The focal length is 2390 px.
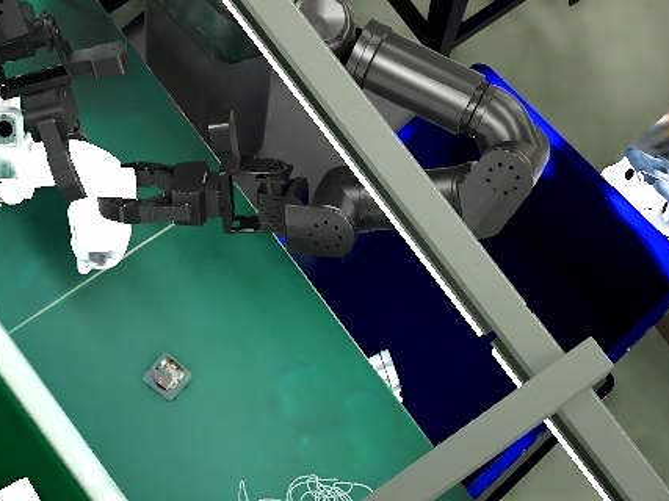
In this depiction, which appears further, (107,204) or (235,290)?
(235,290)

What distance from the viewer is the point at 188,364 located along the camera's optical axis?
337.8 centimetres

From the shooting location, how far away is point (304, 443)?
3357 mm

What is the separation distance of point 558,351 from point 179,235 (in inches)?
48.90

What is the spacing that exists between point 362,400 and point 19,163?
0.60 metres

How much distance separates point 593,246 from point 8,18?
110.0 centimetres

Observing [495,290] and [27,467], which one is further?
[27,467]

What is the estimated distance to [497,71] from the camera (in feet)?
14.28

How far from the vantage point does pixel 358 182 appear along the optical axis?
3.18 metres

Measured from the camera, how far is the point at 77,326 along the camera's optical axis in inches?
133.14

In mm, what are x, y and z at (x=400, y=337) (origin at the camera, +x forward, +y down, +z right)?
(3825, 139, 105)

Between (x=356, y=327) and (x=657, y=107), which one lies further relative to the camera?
(x=657, y=107)

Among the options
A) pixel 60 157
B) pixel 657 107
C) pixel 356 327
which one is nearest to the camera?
pixel 60 157

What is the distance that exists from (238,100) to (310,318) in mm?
430

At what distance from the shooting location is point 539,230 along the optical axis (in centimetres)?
383.1

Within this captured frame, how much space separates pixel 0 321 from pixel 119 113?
356 mm

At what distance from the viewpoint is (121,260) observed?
3.42 m

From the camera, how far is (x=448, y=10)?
4038 millimetres

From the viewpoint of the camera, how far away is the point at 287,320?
11.182 feet

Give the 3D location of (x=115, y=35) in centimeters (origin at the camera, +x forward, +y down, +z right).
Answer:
(351.7, -31.7, -32.3)

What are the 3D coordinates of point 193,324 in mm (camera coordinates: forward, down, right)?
(3396, 106, -200)

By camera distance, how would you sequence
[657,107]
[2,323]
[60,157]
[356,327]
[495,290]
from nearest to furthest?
[495,290]
[60,157]
[2,323]
[356,327]
[657,107]

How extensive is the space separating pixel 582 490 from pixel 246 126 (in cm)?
89.3
